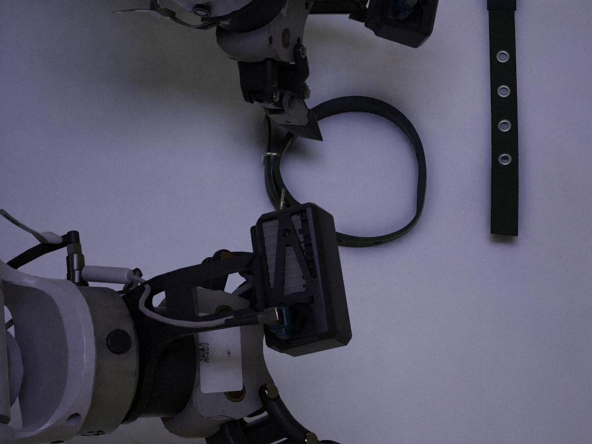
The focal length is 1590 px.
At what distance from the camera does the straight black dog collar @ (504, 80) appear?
~116 cm
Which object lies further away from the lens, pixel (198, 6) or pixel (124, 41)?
Pixel (124, 41)
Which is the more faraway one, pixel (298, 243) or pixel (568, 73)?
Pixel (568, 73)
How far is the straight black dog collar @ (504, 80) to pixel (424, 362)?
~22 cm
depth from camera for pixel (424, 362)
~110 cm
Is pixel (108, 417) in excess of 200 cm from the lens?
No
